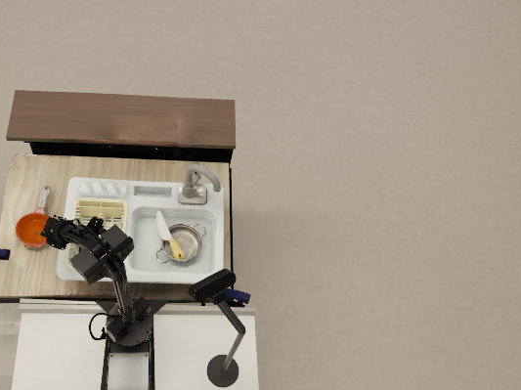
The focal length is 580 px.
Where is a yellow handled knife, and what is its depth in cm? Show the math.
Pixel: (177, 249)
Opposite edges: (156, 216), (180, 259)
Size in the image = √((180 − 156)² + (259 − 216)²) = 49 px
Real size ≈ 12.1 cm
Depth = focal length × real size ÷ size in the image = 580 × 12.1 ÷ 49 = 143.2 cm
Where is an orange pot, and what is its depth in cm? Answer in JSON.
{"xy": [31, 229], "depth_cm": 147.7}
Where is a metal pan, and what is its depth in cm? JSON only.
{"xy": [185, 232], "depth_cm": 148.9}
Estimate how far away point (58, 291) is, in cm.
141.4
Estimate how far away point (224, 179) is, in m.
1.61
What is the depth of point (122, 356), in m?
1.26
